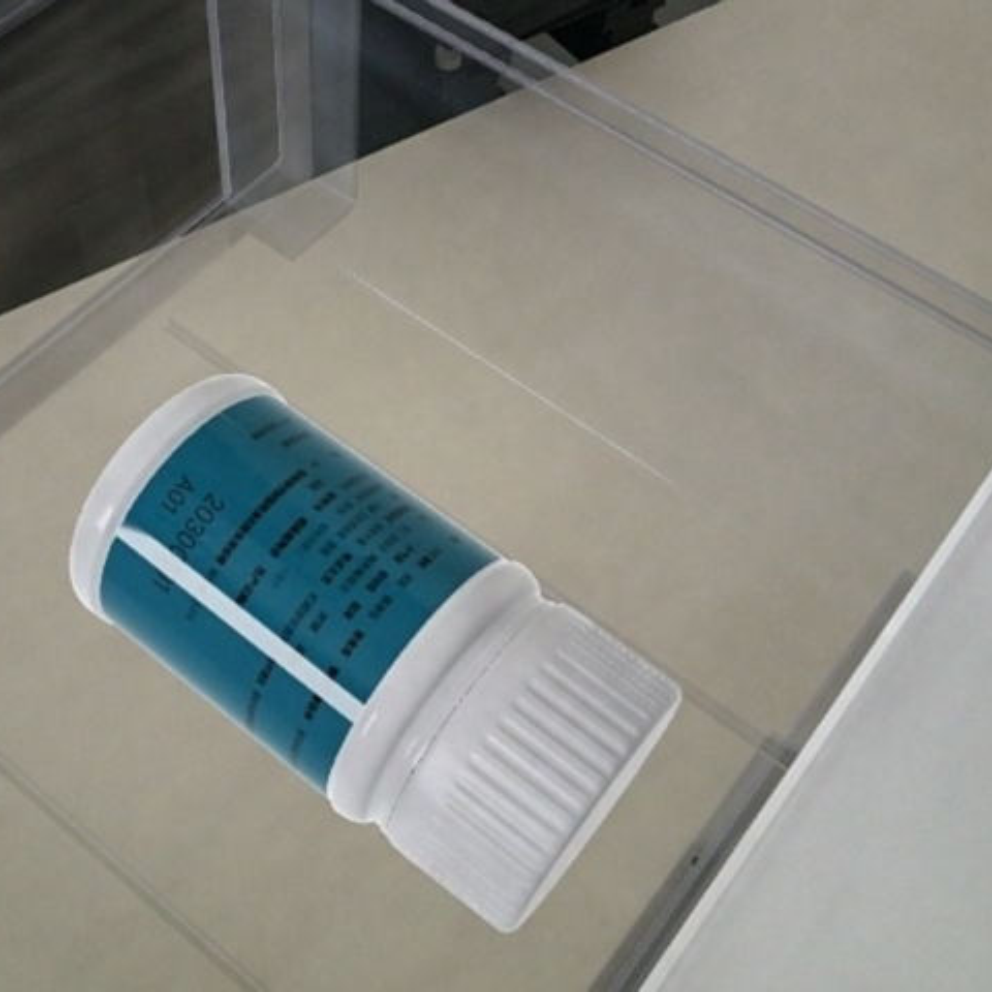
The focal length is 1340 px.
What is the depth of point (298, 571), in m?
0.154
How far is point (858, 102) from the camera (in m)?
0.490
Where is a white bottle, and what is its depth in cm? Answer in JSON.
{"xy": [265, 587], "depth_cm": 15.4}
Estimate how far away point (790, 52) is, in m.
0.503
